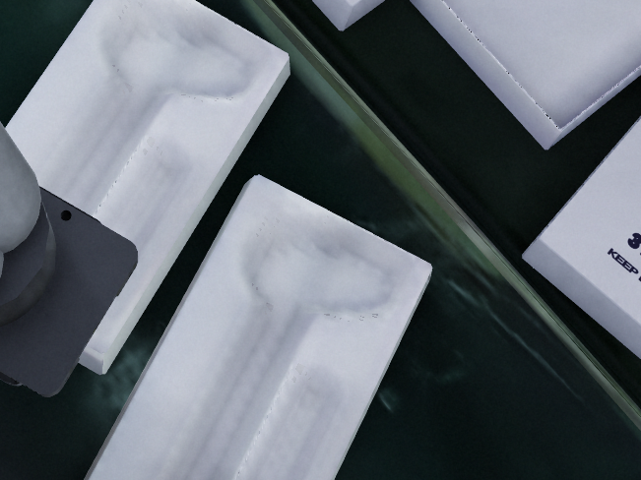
The distance between the lens and point <615, 153> is 847 millimeters.
The z-distance from the camera to point <196, 30> is 864 millimeters.
The camera sees the white moulded tray located at <230, 442> at a depth of 803 millimeters.
Point <532, 80> sits 881 millimeters from the camera.
The estimated depth of point <633, 342> from the camera is 835 millimeters.
The z-distance from the camera to point <164, 359> is 791 millimeters.
Point <331, 65> appears at a camera distance of 870 millimeters.
